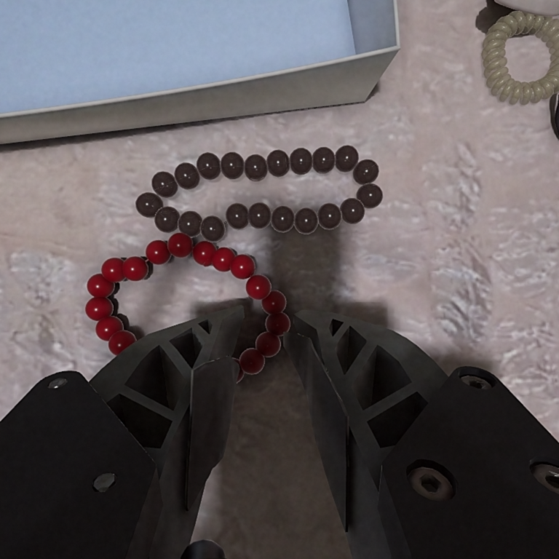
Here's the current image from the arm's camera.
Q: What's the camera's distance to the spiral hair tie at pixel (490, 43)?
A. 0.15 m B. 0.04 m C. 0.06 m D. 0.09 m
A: A
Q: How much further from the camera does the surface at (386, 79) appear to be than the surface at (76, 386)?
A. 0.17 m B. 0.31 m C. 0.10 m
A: C
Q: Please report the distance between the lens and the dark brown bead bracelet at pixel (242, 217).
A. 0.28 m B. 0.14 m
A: B
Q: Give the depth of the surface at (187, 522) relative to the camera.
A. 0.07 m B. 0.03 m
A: A
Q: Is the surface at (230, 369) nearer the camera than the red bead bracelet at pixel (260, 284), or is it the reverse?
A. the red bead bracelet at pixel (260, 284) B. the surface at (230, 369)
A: B
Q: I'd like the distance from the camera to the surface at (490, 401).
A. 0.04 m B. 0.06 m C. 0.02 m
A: B
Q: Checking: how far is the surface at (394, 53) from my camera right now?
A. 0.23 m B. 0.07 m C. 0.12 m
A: C
